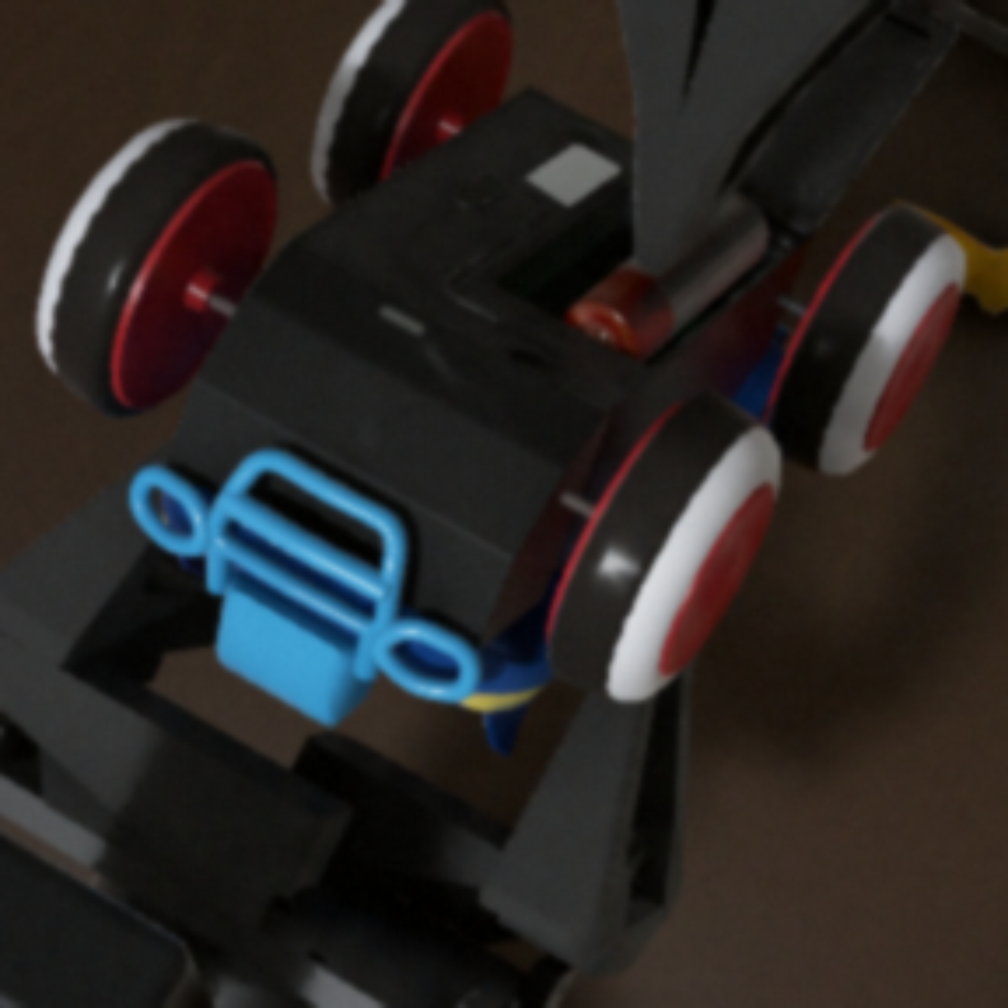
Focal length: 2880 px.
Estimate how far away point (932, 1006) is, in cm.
65.4
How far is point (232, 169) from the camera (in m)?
0.44
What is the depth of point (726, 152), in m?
0.43
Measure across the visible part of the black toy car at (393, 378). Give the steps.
Physical size: about 14.5 cm
Edge pixels: (60, 378), (923, 378)
Size in pixels = 923 - 60 = 863 px
